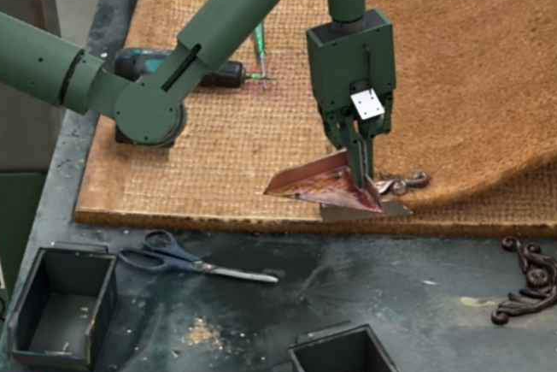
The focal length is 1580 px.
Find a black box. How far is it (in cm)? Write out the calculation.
Location: (80, 268)
Endpoints: (20, 290), (111, 322)
Span in the image = √((111 - 20)² + (322 - 290)²) = 96 px
Actual span ≈ 12.1 cm
Depth = focal length × actual span / span in the image = 1580 × 12.1 / 96 = 199.1 cm
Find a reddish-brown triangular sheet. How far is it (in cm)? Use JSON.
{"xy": [315, 186], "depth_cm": 196.4}
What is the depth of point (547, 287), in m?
1.948
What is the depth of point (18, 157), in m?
2.436
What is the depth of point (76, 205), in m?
2.113
